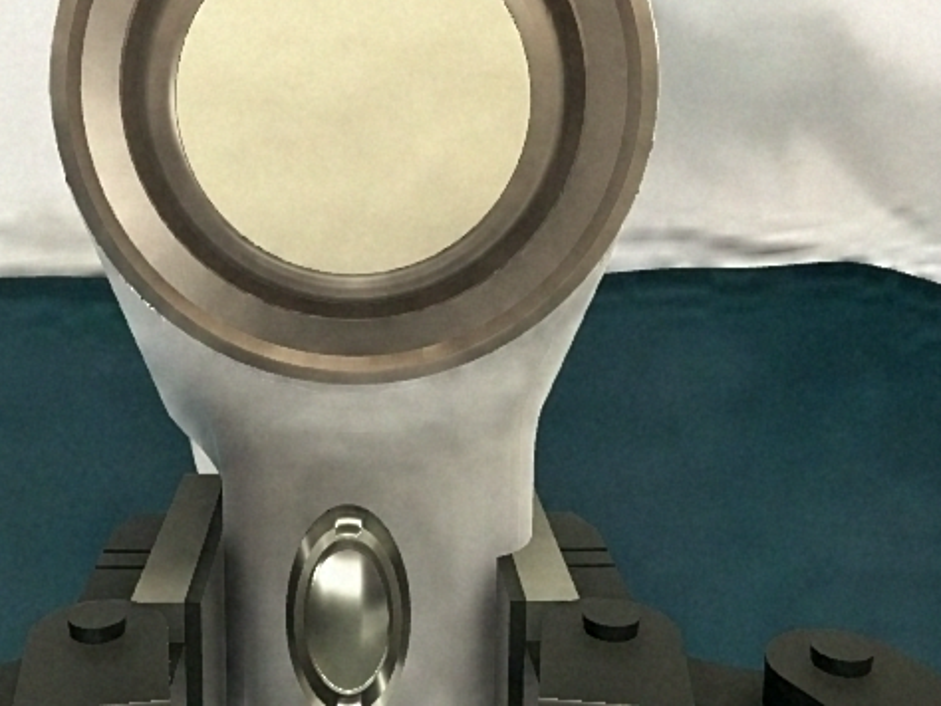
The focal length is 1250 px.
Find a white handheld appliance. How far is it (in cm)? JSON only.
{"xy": [265, 177], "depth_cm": 10.2}
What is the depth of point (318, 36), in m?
0.100
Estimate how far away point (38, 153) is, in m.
0.252
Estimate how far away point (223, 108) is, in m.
0.101
